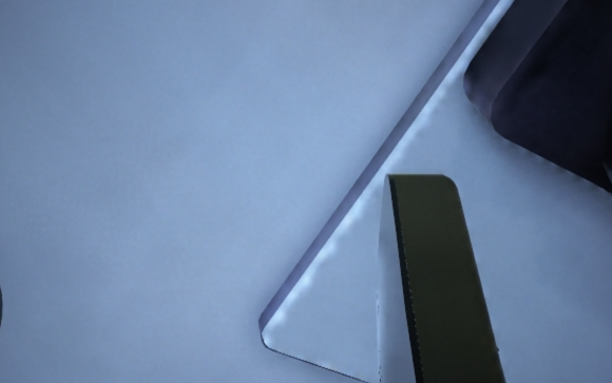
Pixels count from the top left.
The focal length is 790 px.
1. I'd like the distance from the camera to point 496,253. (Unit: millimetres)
182mm
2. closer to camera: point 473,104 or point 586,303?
point 473,104
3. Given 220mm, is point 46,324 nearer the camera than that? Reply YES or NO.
YES
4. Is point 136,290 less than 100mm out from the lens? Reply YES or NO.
NO
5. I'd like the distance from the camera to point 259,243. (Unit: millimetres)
176mm
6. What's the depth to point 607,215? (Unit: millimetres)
182mm
